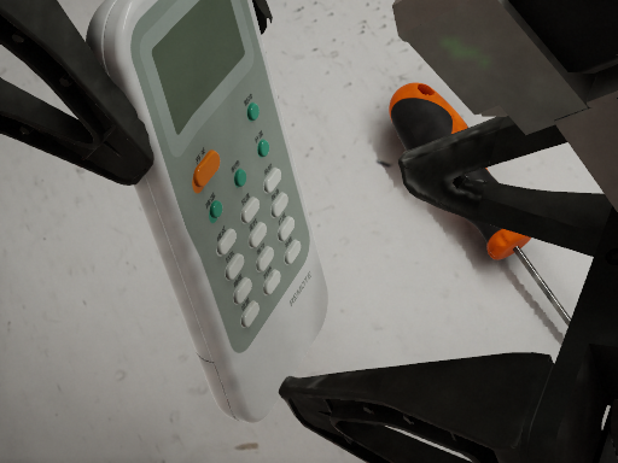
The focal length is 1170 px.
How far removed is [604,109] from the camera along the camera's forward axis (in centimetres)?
20.1

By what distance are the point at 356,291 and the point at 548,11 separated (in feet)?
0.898

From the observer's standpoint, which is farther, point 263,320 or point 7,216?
point 7,216

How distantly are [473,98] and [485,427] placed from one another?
62mm

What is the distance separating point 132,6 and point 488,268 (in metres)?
0.238

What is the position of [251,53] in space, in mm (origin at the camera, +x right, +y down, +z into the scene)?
(-15, -47, 308)

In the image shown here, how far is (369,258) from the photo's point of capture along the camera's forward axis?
465 mm

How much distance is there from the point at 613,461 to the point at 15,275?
0.962ft

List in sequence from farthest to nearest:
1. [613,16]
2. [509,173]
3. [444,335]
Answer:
[509,173]
[444,335]
[613,16]

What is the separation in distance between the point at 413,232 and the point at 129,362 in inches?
4.84

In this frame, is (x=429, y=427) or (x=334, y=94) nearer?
(x=429, y=427)

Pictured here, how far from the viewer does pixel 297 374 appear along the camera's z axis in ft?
1.463

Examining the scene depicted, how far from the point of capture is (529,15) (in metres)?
0.196

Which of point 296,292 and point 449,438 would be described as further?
point 296,292

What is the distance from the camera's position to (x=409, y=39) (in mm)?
208

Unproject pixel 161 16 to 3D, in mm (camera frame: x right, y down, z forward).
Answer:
(-34, -50, 270)

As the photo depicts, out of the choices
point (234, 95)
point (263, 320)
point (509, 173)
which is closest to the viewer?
point (234, 95)

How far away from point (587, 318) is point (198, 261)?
109mm

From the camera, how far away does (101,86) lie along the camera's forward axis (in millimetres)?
262

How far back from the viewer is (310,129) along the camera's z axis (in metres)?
0.492

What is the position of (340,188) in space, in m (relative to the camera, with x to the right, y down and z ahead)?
(0.013, -0.018, 0.479)

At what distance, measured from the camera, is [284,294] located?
341 millimetres

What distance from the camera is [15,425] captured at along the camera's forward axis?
1.447ft
